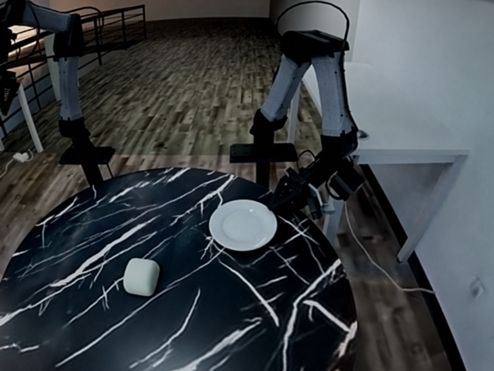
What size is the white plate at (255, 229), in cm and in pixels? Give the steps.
Physical size: about 15.4 cm
Edges: (208, 225), (277, 225)
Apparent size = 277 - 208 = 69 px
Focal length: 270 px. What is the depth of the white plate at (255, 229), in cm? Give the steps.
Distance from the camera = focal length * physical size / apparent size = 270 * 15.4 / 69 = 60.3 cm
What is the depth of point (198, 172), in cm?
75.6
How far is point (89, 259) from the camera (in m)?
0.464
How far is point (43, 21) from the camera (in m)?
0.469
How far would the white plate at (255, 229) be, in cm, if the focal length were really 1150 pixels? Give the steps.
Distance from the camera = focal length * physical size / apparent size = 1150 * 15.4 / 69 = 256.7 cm
